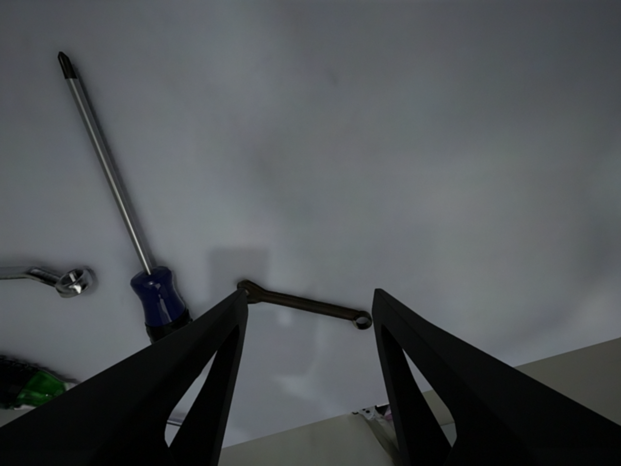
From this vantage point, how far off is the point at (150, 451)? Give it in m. 0.05 m
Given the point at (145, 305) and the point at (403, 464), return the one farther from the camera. the point at (145, 305)
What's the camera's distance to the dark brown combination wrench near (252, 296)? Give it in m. 0.23 m
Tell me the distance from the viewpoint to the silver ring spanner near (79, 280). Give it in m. 0.21 m
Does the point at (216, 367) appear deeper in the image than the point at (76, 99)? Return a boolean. false
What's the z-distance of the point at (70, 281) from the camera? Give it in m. 0.21 m
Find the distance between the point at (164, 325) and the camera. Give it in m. 0.21 m
